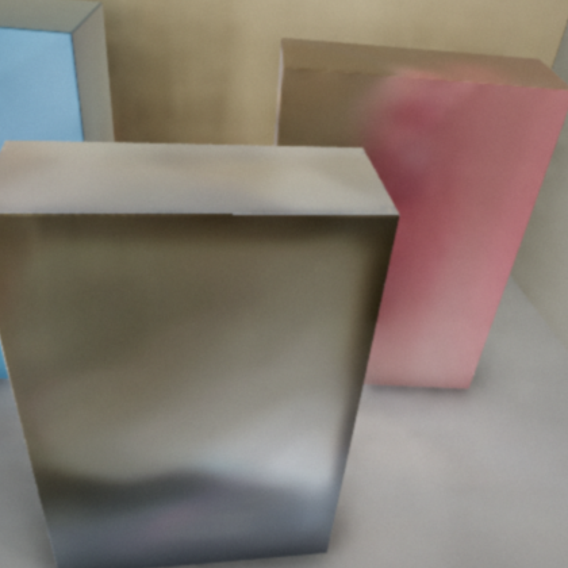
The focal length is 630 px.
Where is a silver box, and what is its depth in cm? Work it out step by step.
Pixel: (148, 411)
Endpoints: (4, 358), (369, 358)
Size in the image = 369 - 4 = 365 px
Actual size ~ 8.2 cm
Depth = focal length * actual size / size in the image = 630 * 8.2 / 365 = 14.2 cm
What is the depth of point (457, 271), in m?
0.231
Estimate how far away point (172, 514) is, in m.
0.177
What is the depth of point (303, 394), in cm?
15.5
